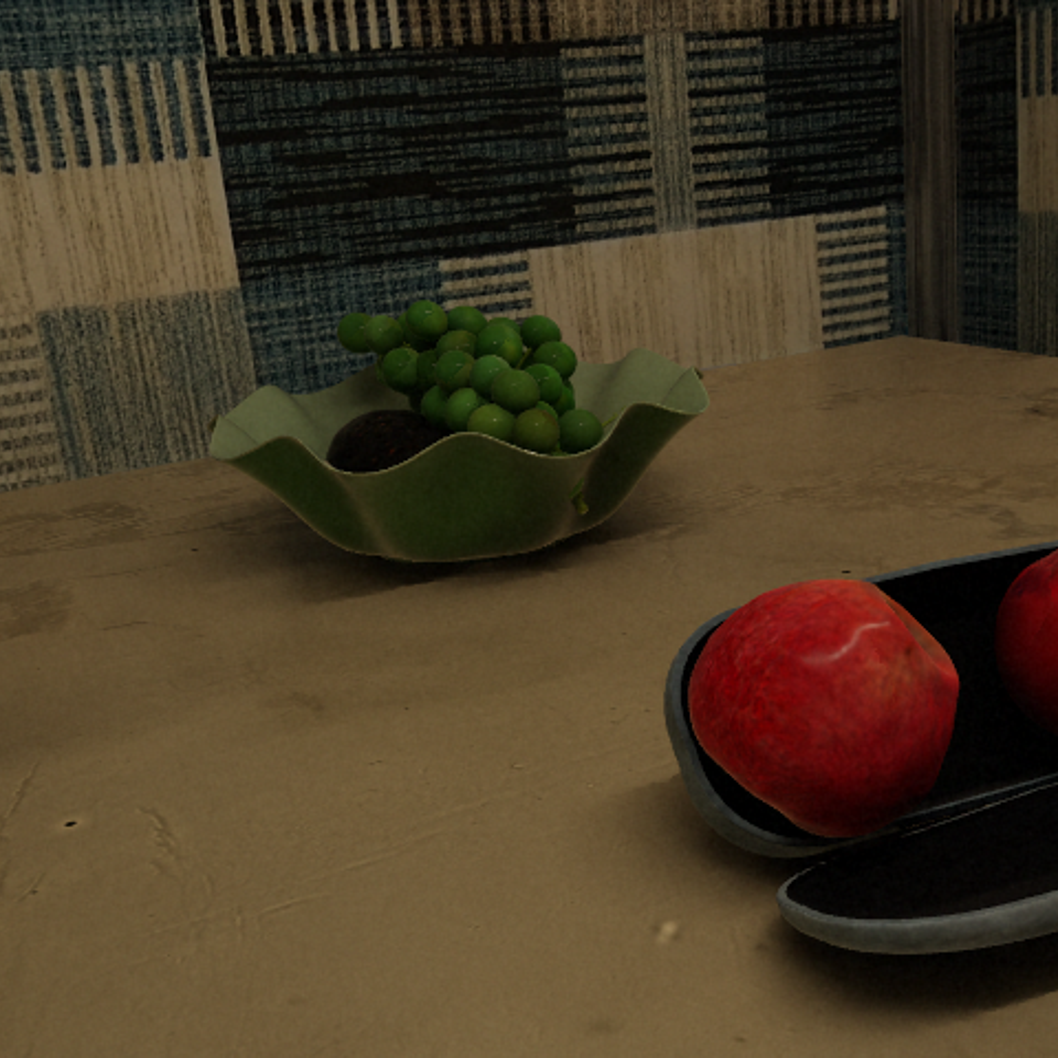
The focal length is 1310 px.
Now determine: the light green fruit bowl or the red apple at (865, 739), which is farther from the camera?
light green fruit bowl
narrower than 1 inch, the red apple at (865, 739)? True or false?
False
